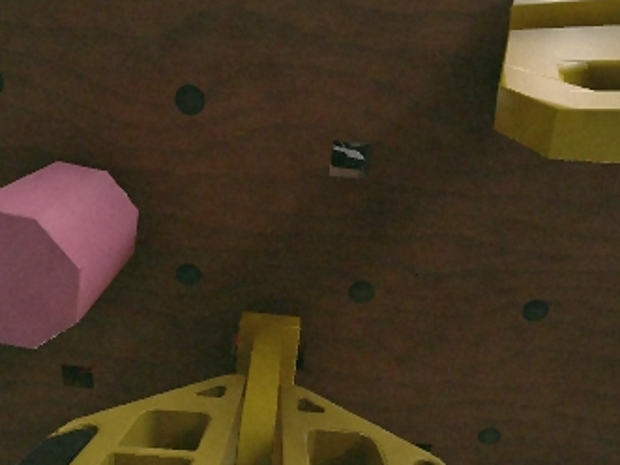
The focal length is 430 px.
Q1. Camera-to-pixel (14,44) range? (in centimeters) Tell me briefly.
A1. Depth: 7.6cm.

Q2. How far is it from pixel (424,439) over to pixel (98,284)? (in centimeters) Answer in a sentence.
A2. My estimate is 9.4cm.

Q3. I want to know how far pixel (14,44) is from pixel (604,375). (in centimeters) Tell me briefly.
A3. ~15.0cm

Q4. Check which of pixel (604,375) and pixel (98,284) is farther from the camera. Answer in a sentence.
A4. It would be pixel (604,375).

Q5. Would you say pixel (502,407) is behind pixel (504,244), depth-wise, from the camera's view? (yes/no)
A5. Yes.

Q6. distance pixel (100,154) and pixel (502,407)
(in centimeters) Tell me briefly.
A6. Roughly 11.5cm in a straight line.

